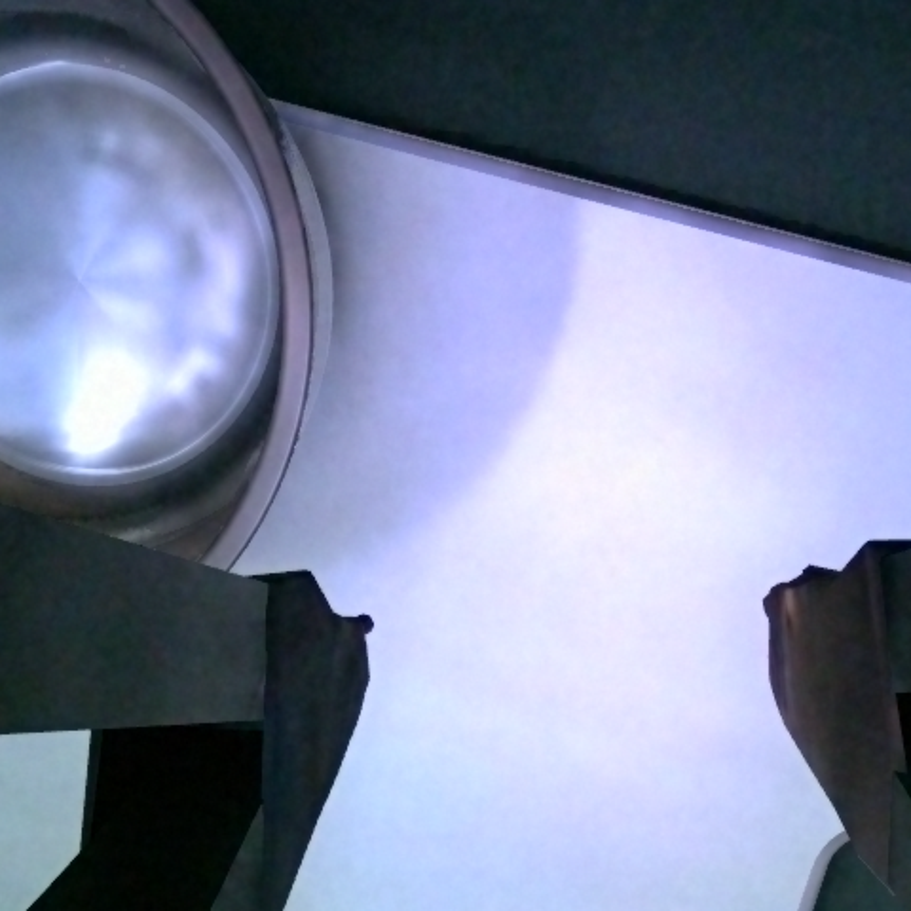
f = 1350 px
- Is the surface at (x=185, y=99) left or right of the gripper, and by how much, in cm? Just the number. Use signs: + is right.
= -6.5
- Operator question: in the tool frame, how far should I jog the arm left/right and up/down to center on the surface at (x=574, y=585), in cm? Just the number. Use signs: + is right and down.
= [0.4, 3.2]
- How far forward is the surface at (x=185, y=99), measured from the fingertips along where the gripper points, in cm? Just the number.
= 12.1
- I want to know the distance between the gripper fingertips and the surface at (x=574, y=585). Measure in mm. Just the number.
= 116
